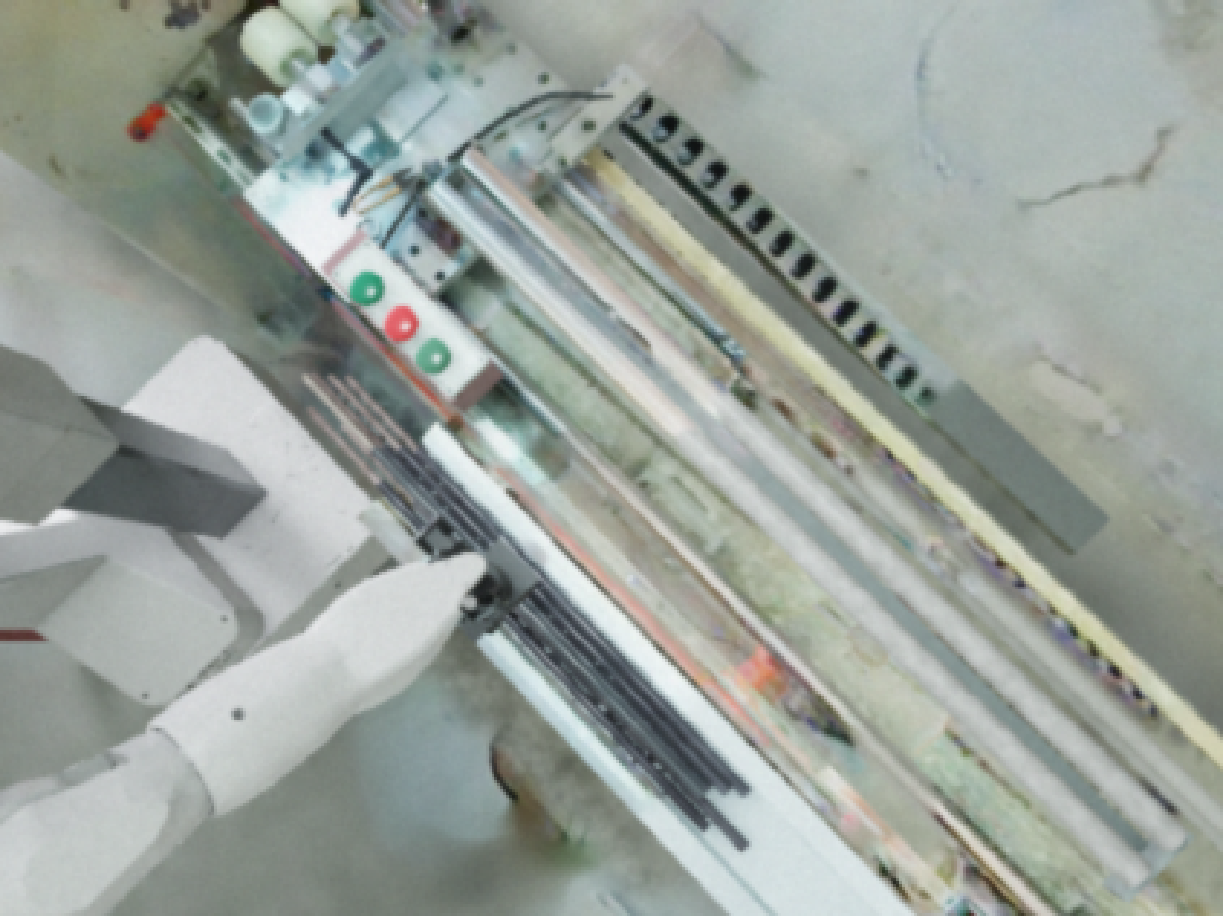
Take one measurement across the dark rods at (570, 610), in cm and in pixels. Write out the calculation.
True span ≈ 72.0 cm
Edge pixels: (344, 375), (747, 794)
Apparent span = sqrt((747 - 344)^2 + (794 - 375)^2) = 581 px
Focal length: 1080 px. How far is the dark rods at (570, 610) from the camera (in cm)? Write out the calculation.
Distance = focal length * true span / apparent span = 1080 * 72.0 / 581 = 133.8 cm
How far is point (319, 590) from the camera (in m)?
1.918
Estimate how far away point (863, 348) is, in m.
1.322
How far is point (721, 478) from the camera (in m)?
1.179
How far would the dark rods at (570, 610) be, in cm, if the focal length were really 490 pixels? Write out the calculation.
Distance = focal length * true span / apparent span = 490 * 72.0 / 581 = 60.7 cm
